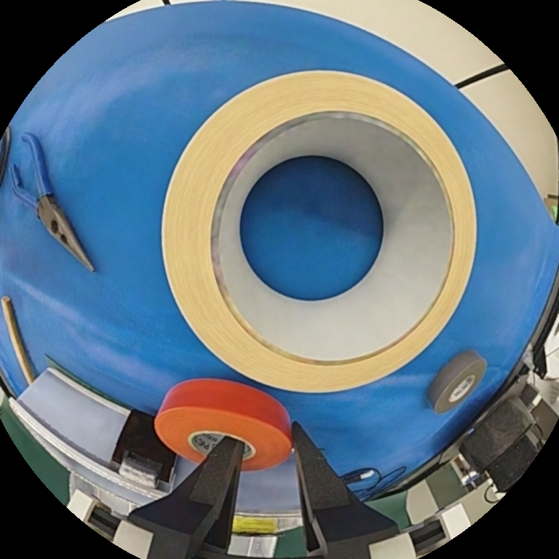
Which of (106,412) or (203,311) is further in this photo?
(106,412)

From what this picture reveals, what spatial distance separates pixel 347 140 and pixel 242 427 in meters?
0.12

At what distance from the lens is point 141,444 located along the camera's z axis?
4.12 inches

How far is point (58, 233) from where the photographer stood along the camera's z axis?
0.08 meters

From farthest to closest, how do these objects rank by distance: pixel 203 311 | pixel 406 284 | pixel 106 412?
1. pixel 106 412
2. pixel 406 284
3. pixel 203 311

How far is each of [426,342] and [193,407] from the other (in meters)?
0.10

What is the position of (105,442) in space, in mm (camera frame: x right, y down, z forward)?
(-141, 132, 96)

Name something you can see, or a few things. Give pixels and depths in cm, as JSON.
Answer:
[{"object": "blue-handled needle-nose pliers", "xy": [47, 205], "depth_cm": 7.6}, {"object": "gray tape roll", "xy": [465, 370], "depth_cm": 12.8}, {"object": "red tape roll", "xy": [195, 434], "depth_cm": 8.1}, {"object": "wide tape roll", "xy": [431, 209], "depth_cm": 6.3}]

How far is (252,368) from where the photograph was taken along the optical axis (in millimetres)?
69

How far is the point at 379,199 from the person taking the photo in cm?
9.8

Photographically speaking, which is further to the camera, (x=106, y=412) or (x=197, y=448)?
(x=106, y=412)

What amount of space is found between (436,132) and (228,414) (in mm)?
130

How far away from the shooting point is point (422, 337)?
70 millimetres

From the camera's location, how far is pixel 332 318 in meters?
0.10

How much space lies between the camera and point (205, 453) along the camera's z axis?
0.09m

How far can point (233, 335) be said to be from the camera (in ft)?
0.21

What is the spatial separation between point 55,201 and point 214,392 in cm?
16.1

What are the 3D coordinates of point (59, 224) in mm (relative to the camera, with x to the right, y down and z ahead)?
(-140, -35, 82)
